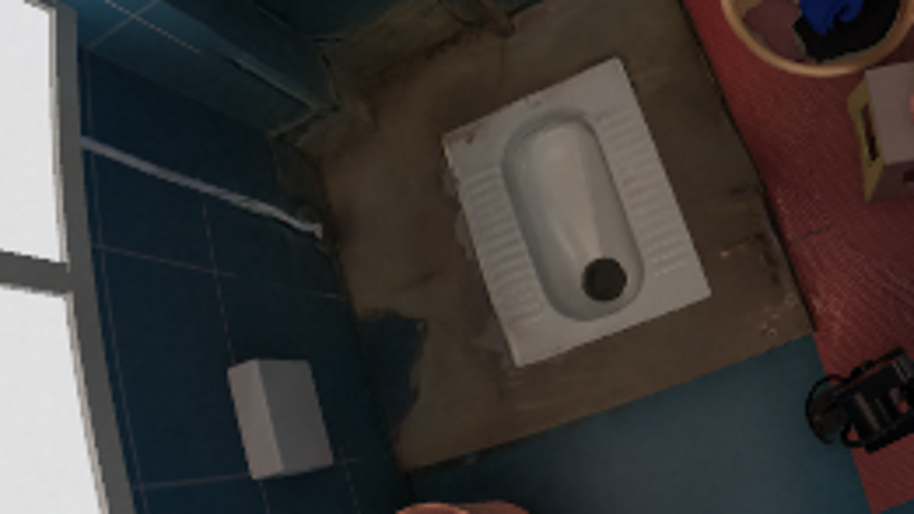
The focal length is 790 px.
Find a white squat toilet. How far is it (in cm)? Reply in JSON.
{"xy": [534, 211], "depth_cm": 157.4}
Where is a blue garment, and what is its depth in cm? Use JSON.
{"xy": [821, 8], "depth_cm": 133.1}
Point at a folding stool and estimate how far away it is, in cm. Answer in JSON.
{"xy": [887, 113], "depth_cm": 113.8}
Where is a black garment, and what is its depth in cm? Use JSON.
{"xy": [835, 40], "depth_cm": 133.0}
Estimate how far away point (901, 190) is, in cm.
124.6
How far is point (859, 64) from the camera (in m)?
1.254
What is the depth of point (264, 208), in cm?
138.2
